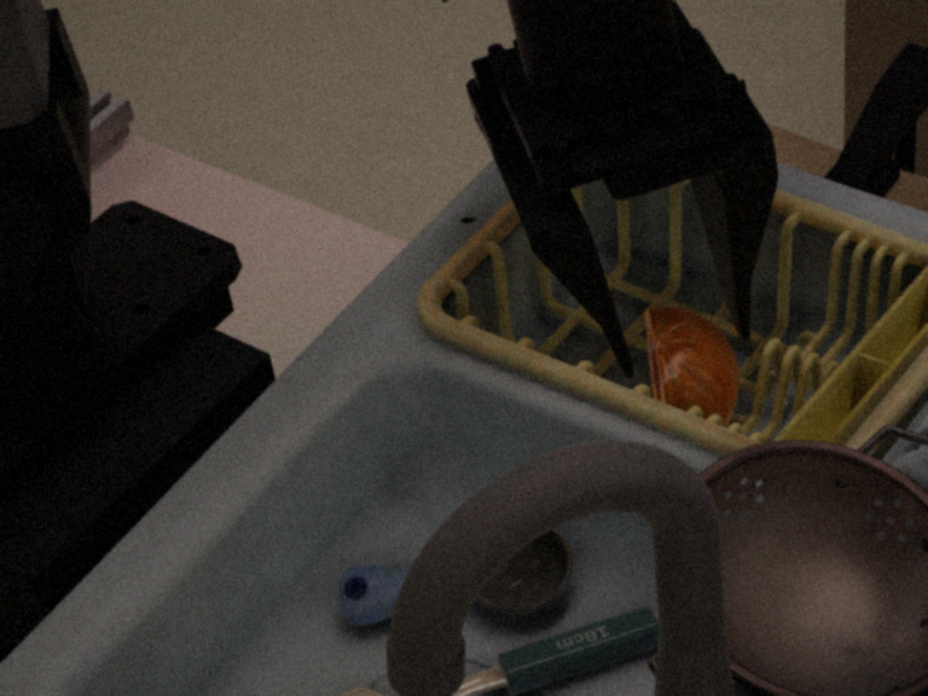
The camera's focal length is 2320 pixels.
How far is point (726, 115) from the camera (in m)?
0.819
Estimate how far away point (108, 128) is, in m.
1.181
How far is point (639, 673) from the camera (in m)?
0.828
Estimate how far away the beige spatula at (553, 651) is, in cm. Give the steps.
Actual span ≈ 1.5 cm
Endpoints: (549, 637), (563, 678)
Span in pixels = √((563 − 549)² + (678 − 637)²) = 43 px
Distance from the camera = focal length × actual span / span in pixels = 2320 × 1.5 / 43 = 80.9 cm
